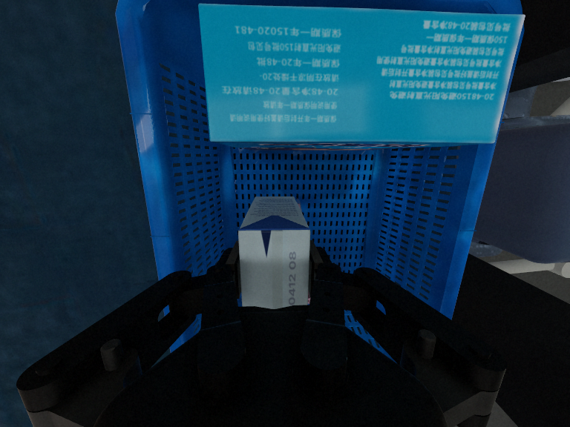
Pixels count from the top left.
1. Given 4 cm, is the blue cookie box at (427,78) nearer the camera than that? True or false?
false
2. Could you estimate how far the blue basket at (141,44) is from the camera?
The camera is 13.5 cm from the blue basket at (141,44).
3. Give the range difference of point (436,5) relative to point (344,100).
by 4.7 cm
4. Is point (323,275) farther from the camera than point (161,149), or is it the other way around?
My answer is point (161,149).
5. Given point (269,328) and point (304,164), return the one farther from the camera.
Point (304,164) is the farther one.
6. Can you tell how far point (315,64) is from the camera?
Around 9.0 cm.
